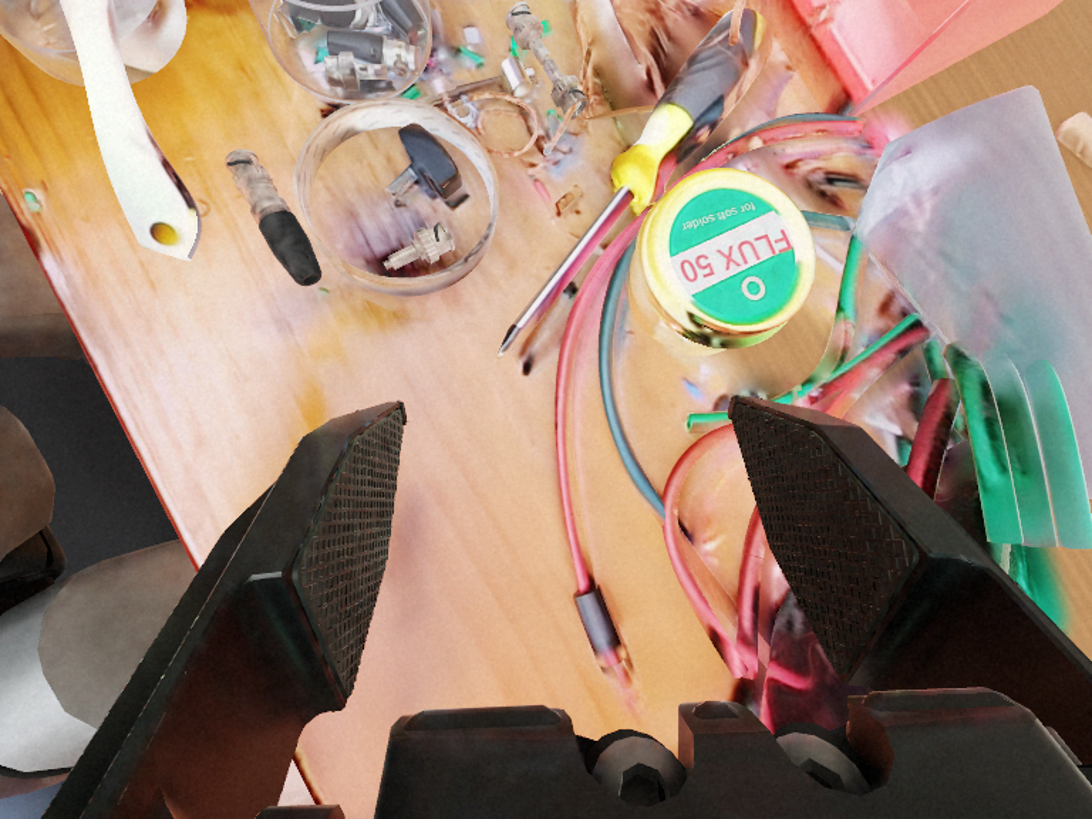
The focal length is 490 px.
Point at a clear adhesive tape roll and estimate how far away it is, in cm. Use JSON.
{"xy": [357, 114], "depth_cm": 21.1}
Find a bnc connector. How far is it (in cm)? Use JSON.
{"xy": [262, 195], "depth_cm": 20.1}
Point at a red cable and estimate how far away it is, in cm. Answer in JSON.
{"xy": [595, 616], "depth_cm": 19.8}
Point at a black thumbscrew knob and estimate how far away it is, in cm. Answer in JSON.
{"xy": [431, 174], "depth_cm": 21.5}
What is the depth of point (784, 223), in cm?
20.7
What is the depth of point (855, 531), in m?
0.067
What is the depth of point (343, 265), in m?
0.197
